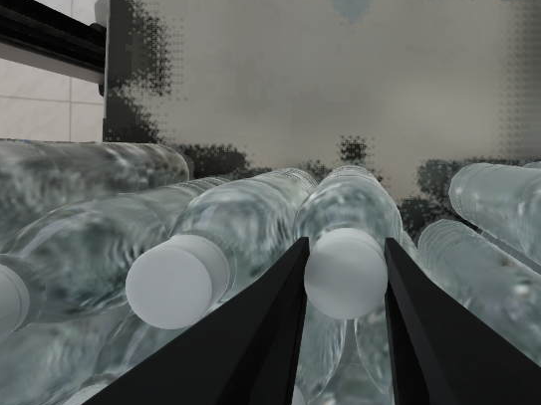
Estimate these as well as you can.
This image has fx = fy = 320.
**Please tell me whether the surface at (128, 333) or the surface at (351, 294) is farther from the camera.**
The farther one is the surface at (128, 333).

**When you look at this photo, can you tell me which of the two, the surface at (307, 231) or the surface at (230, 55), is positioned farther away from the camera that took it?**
The farther one is the surface at (230, 55).

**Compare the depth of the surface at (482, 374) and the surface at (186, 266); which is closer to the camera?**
It's the surface at (482, 374).

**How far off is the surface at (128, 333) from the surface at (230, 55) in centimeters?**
Roughly 24.4 centimeters.

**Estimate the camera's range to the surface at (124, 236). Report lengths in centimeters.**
Estimated at 17.8 centimeters.

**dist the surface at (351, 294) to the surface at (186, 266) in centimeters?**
It's about 5.3 centimeters.

